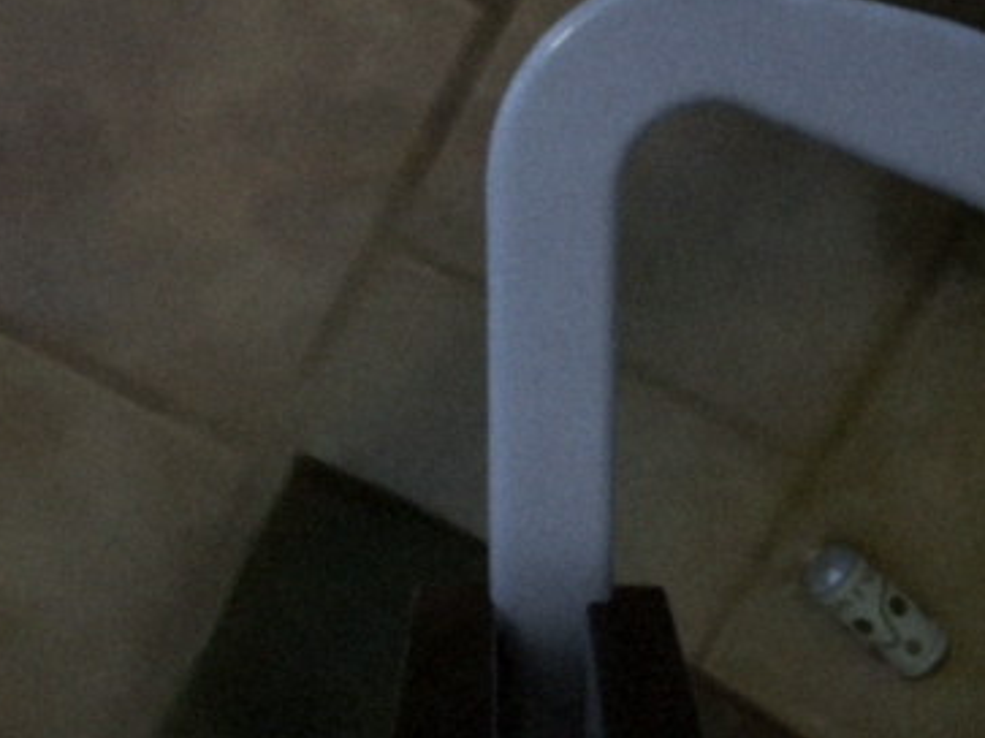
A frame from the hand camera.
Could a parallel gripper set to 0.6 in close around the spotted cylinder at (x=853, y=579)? no
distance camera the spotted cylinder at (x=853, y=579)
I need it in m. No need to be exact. approximately 0.95 m
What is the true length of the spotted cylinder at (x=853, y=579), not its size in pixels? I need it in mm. approximately 98 mm
